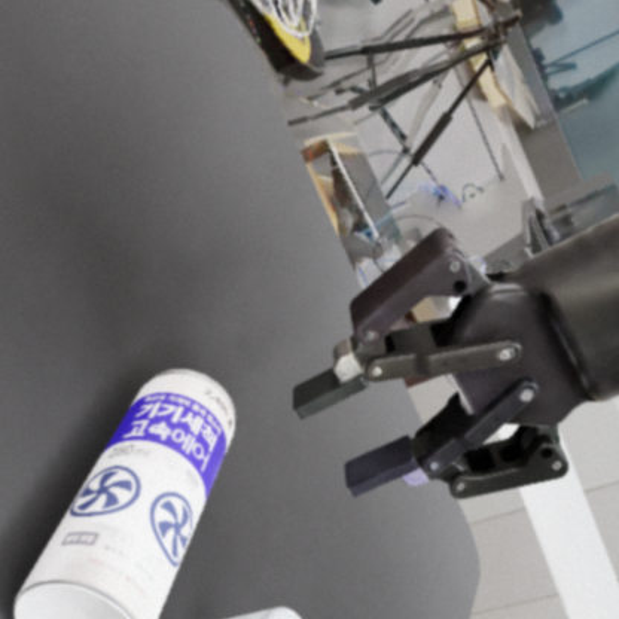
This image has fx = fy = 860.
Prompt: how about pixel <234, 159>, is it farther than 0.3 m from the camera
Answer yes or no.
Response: Yes

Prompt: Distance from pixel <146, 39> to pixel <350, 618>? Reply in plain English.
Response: Straight line: 0.494 m.

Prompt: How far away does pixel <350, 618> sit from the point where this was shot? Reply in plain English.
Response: That's 0.649 m.

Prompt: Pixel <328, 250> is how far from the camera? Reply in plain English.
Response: About 0.916 m from the camera.

